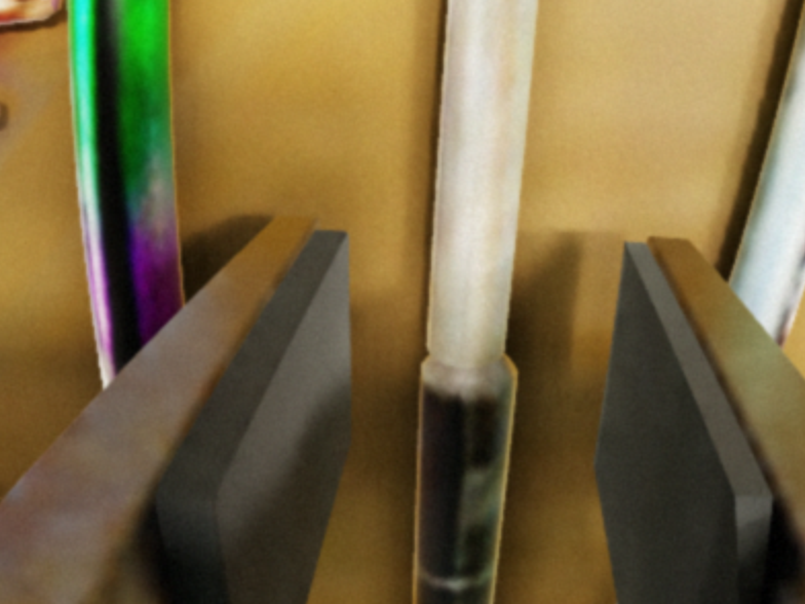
The gripper is lined up with point (231,224) once it moves 3 cm to the left and 1 cm up.
The distance from the camera to point (231,224) is 9 cm.
